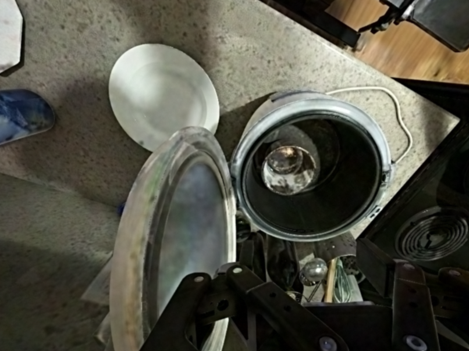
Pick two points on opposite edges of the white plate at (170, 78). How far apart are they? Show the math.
Physical size ≈ 22.3 cm
Edge pixels: (112, 108), (210, 80)
Size in pixels = √((210 - 112)² + (108 - 80)²) = 102 px
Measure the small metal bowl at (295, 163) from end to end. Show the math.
Physical size ≈ 11.0 cm
Edge pixels: (265, 152), (309, 185)
Size in pixels = √((309 - 265)² + (185 - 152)²) = 55 px
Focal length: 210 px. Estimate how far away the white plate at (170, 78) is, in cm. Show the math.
Distance = focal length · physical size / size in pixels = 210 · 22.3 / 102 = 45.9 cm
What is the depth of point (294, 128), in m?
0.45
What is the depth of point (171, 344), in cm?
6.8
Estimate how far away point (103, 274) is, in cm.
46.6
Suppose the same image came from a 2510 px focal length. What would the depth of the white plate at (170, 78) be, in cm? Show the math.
Distance = focal length · physical size / size in pixels = 2510 · 22.3 / 102 = 548.8 cm
